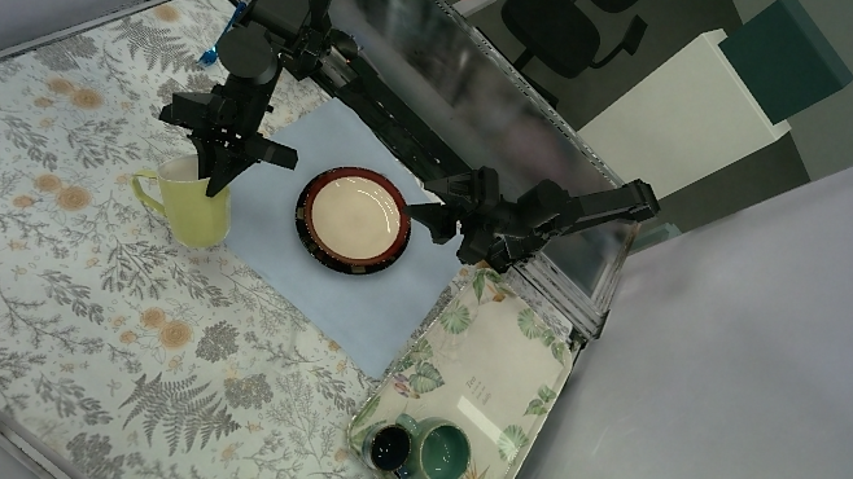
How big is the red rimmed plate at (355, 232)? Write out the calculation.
True size ≈ 20.3 cm
Edges: (318, 178), (394, 253)
Apparent size = √((394 - 318)² + (253 - 178)²) = 107 px
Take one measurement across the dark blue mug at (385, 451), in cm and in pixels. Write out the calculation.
True size ≈ 7.7 cm
Edges: (362, 451), (410, 451)
Apparent size = 410 - 362 = 48 px
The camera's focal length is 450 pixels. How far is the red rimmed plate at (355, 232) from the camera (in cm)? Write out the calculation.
Depth = focal length · true size / apparent size = 450 · 20.3 / 107 = 85.4 cm
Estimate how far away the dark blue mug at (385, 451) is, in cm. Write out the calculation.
Depth = focal length · true size / apparent size = 450 · 7.7 / 48 = 72.2 cm
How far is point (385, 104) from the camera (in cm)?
106.8
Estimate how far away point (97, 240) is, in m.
0.69
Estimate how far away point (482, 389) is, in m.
0.90
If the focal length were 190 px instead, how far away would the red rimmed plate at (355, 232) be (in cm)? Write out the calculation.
Depth = focal length · true size / apparent size = 190 · 20.3 / 107 = 36.0 cm
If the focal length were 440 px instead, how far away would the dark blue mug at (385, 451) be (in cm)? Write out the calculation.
Depth = focal length · true size / apparent size = 440 · 7.7 / 48 = 70.6 cm
